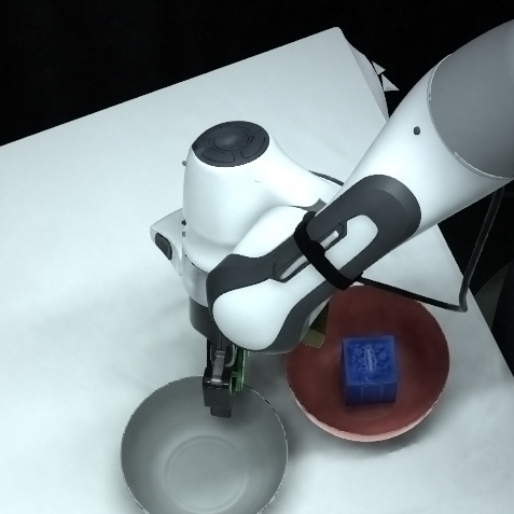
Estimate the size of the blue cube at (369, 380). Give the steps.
Physical span ~ 7.3 cm
Edge pixels: (366, 337), (372, 404)
Span in pixels = sqrt((372 - 366)**2 + (404 - 337)**2) = 67 px
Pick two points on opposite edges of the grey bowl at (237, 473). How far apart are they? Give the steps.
Physical span ~ 17.1 cm
Edge pixels: (121, 440), (284, 474)
Span in pixels = sqrt((284 - 121)**2 + (474 - 440)**2) = 167 px
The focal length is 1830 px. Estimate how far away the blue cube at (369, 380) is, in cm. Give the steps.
Depth = focal length * physical span / span in pixels = 1830 * 7.3 / 67 = 199.4 cm
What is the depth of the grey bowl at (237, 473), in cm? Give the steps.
Depth = focal length * physical span / span in pixels = 1830 * 17.1 / 167 = 187.4 cm
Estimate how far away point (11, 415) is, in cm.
196.3
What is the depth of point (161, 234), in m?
1.78
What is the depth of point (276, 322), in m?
1.58
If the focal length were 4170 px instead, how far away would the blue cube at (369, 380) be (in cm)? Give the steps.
Depth = focal length * physical span / span in pixels = 4170 * 7.3 / 67 = 454.3 cm
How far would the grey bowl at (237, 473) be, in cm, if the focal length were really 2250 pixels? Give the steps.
Depth = focal length * physical span / span in pixels = 2250 * 17.1 / 167 = 230.4 cm
